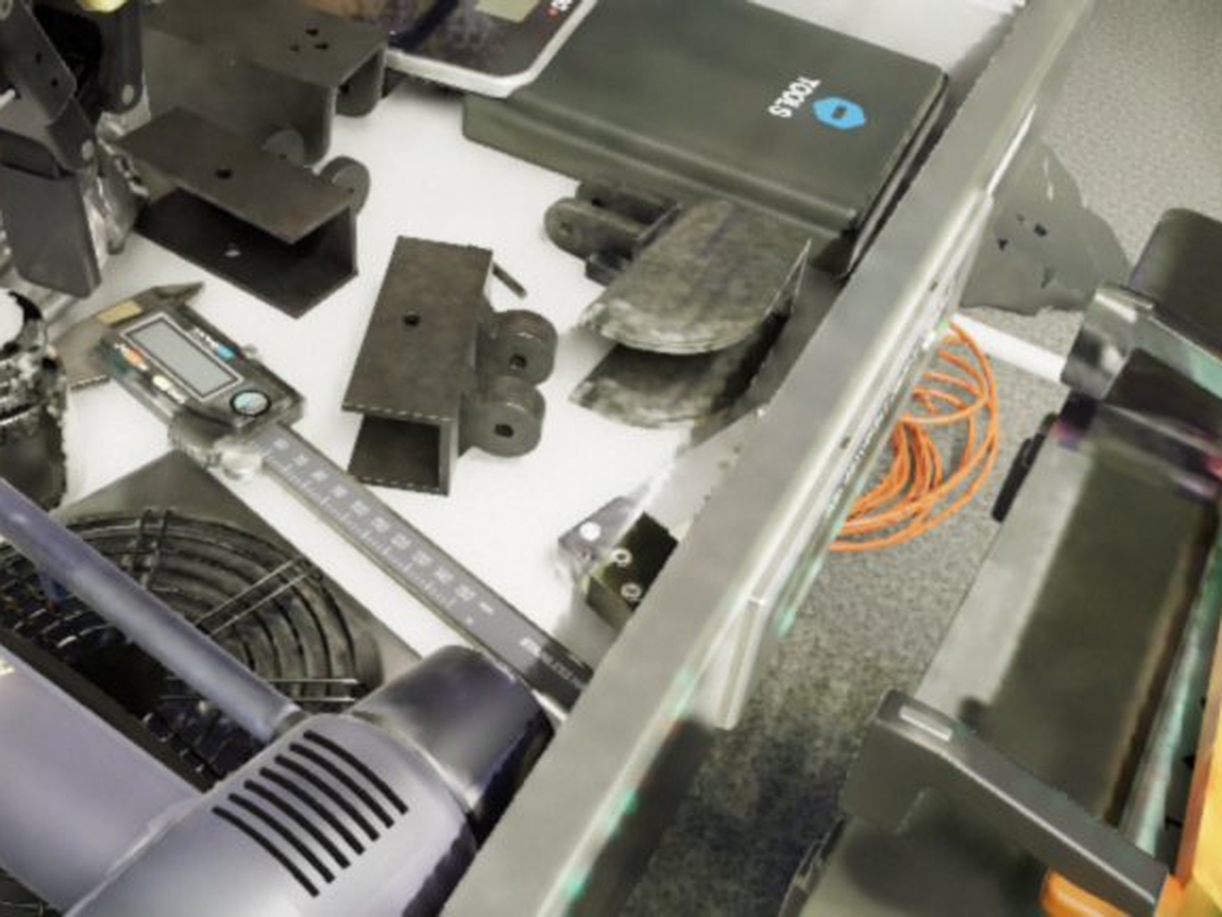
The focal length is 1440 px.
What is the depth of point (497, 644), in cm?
38.6
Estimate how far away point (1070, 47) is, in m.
0.591
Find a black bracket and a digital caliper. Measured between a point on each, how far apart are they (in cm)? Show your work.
Black bracket: pixel (270, 192), depth ~ 46.2 cm
Digital caliper: pixel (149, 336), depth ~ 43.8 cm
Difference across the image ~ 5.6 cm
Depth difference = 46.2 - 43.8 = 2.4 cm
Straight-line distance = sqrt(difference across the image**2 + depth difference**2) = sqrt(5.6**2 + 2.4**2) = 6.1 cm
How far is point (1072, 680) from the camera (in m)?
0.481
